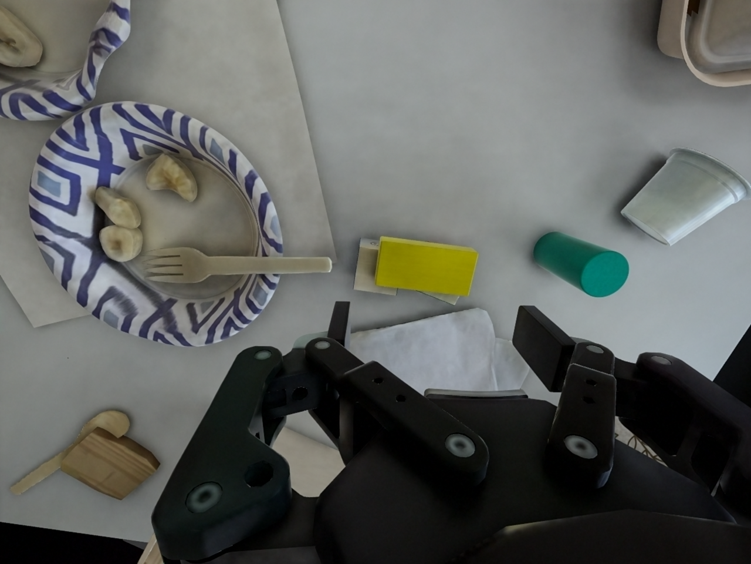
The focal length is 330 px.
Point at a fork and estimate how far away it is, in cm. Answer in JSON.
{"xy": [197, 263], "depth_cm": 22.9}
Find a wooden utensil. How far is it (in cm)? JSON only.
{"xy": [117, 427], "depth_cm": 29.1}
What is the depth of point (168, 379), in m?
0.280
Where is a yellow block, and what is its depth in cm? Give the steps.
Position in the image: (452, 277)
Opposite edges: (377, 260), (474, 272)
Apparent size = √((474 − 377)² + (272 − 260)²) = 98 px
Actual size ≈ 6.0 cm
Depth = focal length × actual size / apparent size = 330 × 6.0 / 98 = 20.2 cm
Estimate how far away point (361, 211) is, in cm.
23.8
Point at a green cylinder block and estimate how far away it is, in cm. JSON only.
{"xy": [596, 270], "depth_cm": 19.2}
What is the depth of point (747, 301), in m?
0.266
